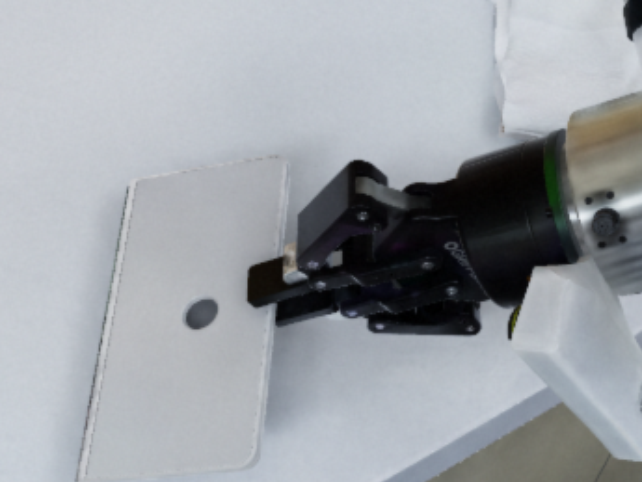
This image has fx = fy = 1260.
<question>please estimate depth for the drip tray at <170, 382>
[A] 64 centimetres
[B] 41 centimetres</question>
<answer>A</answer>
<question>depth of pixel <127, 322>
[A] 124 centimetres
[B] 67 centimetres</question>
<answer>B</answer>
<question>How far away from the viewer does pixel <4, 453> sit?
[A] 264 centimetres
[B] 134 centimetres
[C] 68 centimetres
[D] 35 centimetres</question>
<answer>C</answer>
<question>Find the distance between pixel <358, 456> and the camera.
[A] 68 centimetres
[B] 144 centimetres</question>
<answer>A</answer>
